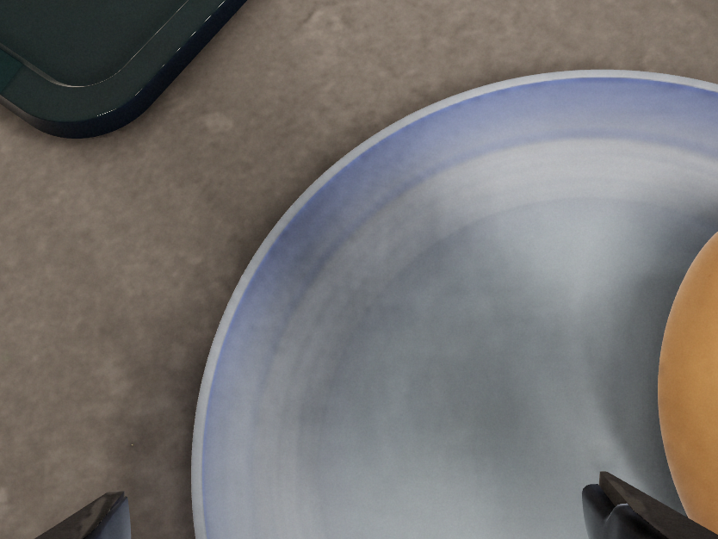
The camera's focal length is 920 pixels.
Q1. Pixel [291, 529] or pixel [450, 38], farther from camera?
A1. pixel [450, 38]

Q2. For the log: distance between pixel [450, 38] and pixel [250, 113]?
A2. 6.5 cm

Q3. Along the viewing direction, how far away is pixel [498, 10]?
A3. 28.3 cm

